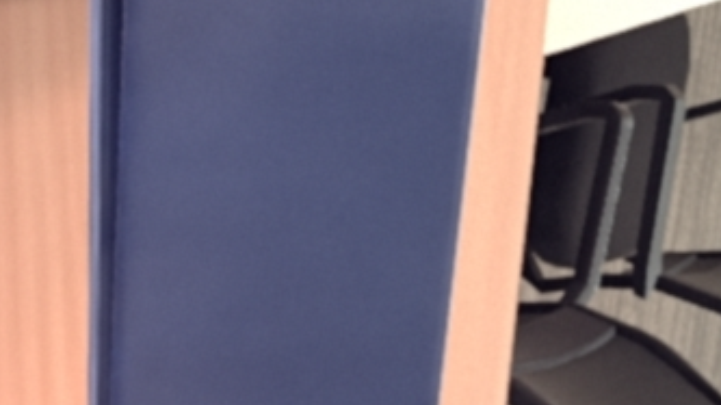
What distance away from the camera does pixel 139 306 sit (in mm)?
141

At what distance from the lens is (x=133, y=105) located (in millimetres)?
134

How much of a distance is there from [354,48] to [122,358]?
4.2 centimetres

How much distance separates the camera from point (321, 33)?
0.429 feet

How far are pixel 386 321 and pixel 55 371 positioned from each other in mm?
333

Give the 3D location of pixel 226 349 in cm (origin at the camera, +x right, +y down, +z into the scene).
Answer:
(-1.4, 1.6, 14.2)

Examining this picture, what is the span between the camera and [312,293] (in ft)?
0.459

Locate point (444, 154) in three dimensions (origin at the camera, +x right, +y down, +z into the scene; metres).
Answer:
(0.008, -0.005, 0.135)

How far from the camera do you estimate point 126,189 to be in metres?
0.137

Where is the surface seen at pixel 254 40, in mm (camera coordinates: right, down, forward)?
(-10, -16, 131)

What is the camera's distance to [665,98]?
184.0cm

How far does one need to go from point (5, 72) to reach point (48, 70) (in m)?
0.018

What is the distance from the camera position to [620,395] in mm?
1582

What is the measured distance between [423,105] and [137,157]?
2.9 cm

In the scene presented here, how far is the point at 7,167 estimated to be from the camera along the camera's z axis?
413 millimetres

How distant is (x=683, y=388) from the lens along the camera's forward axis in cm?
167.4

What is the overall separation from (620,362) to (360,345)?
1572 mm
